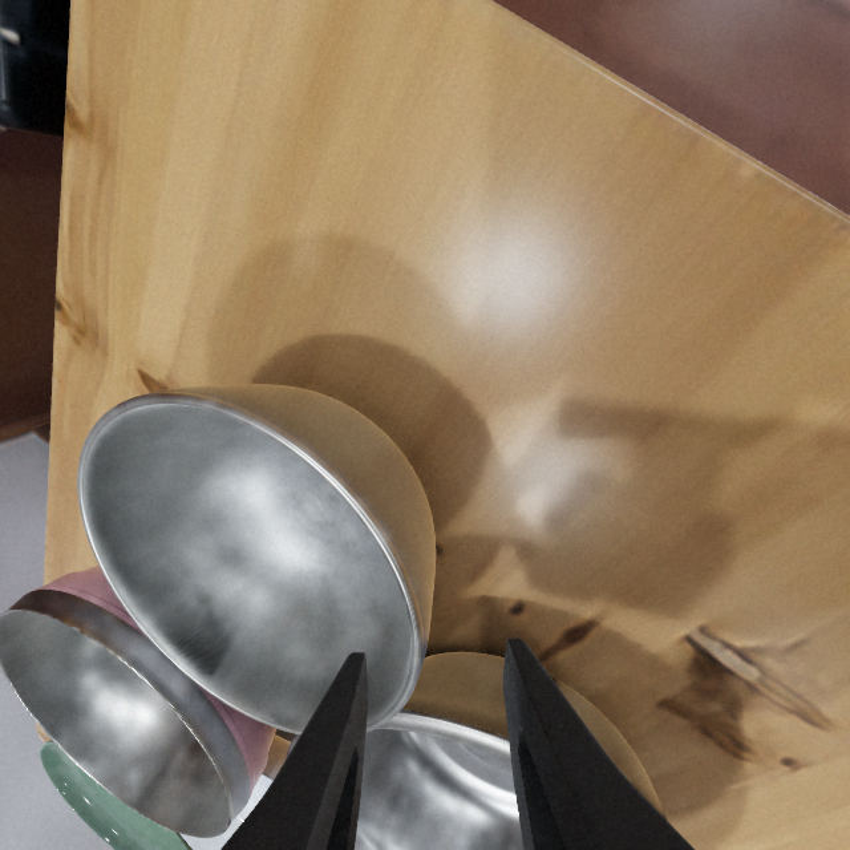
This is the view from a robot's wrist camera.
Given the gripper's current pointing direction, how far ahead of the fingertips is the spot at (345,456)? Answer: 0.024 m in the pointing direction.
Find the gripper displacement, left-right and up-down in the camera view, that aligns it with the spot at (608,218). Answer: Shift it 0.043 m right and 0.087 m up.
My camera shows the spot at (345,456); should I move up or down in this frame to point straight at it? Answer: Go up to aim at the spot at (345,456).
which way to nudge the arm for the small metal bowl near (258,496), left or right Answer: The answer is left.
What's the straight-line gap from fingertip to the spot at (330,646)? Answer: About 0.079 m straight-line.
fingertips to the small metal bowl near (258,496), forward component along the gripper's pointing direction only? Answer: Looks like 0.076 m.
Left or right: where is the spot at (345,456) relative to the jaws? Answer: Left, I think.
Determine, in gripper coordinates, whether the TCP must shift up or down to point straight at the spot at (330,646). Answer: The gripper should go down.
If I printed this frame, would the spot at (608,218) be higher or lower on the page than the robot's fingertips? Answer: The spot at (608,218) is higher in the frame.
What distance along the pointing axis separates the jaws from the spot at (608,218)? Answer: 0.054 m more.
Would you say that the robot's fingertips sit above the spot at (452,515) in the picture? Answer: No.
